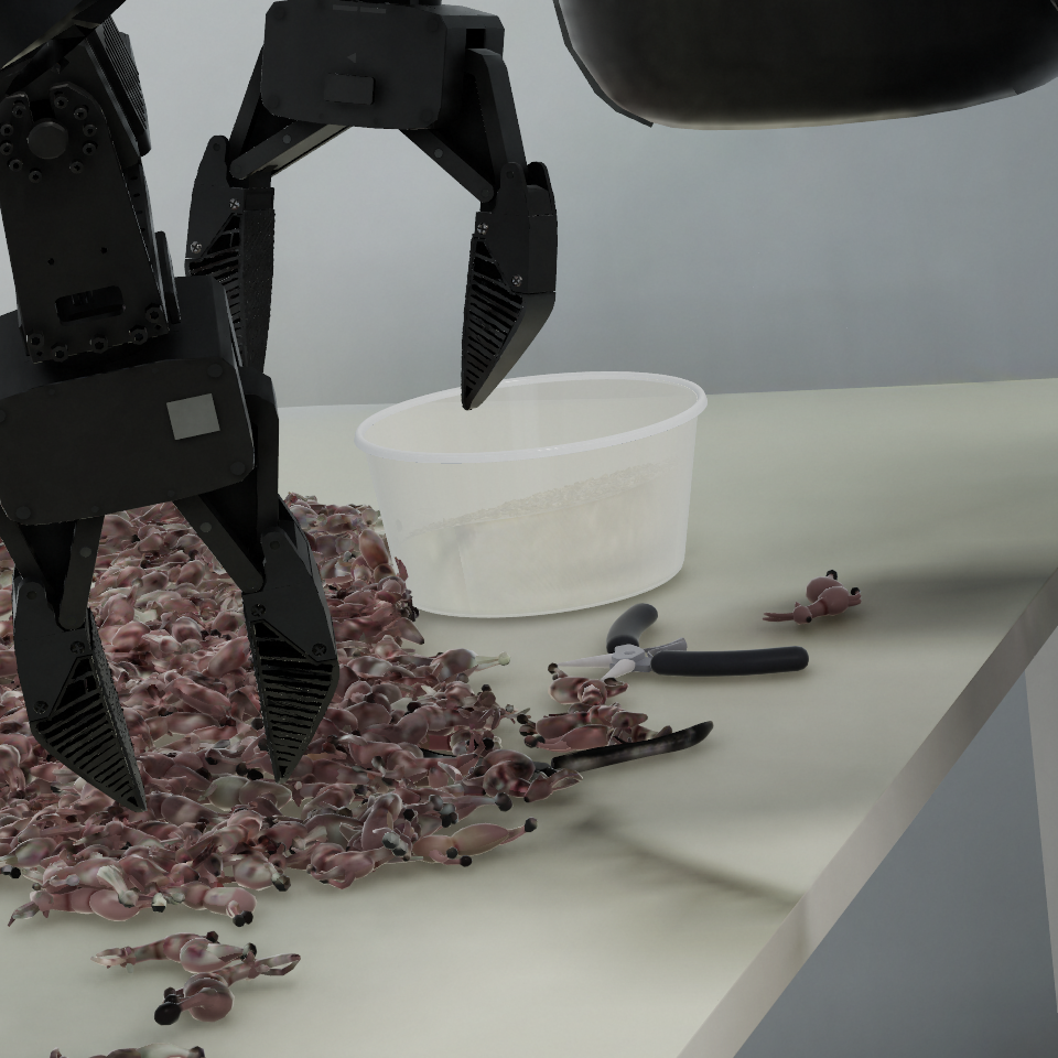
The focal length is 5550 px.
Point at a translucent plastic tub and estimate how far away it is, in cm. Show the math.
Location: (526, 531)
Endpoints: (381, 514), (691, 475)
Size in the image = √((691 − 381)² + (514 − 475)²) = 312 px
Physical size ≈ 12.7 cm
Distance from the camera = focal length × physical size ÷ size in the image = 5550 × 12.7 ÷ 312 = 225.9 cm
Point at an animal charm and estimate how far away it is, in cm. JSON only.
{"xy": [561, 684], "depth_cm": 210.2}
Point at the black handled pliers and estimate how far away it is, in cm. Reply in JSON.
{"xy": [671, 660], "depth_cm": 212.3}
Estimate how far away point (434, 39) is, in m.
2.140
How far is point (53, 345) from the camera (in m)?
1.647
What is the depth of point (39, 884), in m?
1.910
